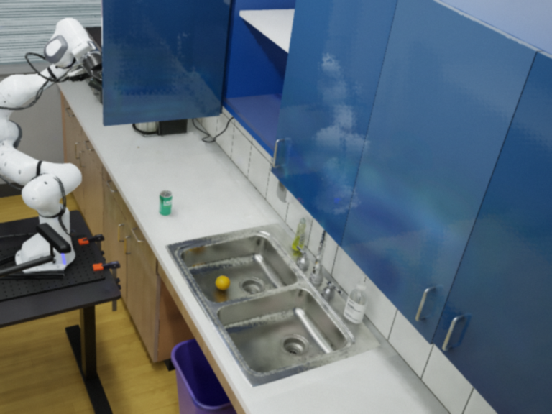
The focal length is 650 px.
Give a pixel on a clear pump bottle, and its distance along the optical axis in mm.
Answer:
[354,307], 2477 mm

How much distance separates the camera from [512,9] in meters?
1.47

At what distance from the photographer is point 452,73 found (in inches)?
56.49

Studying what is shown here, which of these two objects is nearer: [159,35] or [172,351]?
[159,35]

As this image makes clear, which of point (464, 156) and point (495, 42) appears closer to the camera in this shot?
point (495, 42)

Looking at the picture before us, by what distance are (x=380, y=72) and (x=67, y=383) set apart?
2292 mm

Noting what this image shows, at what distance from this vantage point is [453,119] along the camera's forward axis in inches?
57.31

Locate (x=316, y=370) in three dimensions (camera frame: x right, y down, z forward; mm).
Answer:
(142, 573, 2293)

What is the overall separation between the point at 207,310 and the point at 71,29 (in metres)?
1.15

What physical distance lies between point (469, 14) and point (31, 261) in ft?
4.86

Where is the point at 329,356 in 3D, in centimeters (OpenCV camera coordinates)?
(19.2, 53.8, 235.1)

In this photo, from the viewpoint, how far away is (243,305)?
2.56 metres

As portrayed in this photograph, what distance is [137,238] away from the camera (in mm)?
3067

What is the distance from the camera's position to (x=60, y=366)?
3.23 metres

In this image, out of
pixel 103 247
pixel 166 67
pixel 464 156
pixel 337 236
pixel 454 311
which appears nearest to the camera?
pixel 464 156

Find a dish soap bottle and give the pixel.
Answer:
(300, 226)

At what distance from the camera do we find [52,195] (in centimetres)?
237.2

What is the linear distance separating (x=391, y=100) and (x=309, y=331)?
1.27 metres

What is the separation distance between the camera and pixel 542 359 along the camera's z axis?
1343 millimetres

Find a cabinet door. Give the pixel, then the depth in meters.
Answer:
[146, 298], 3.129 meters
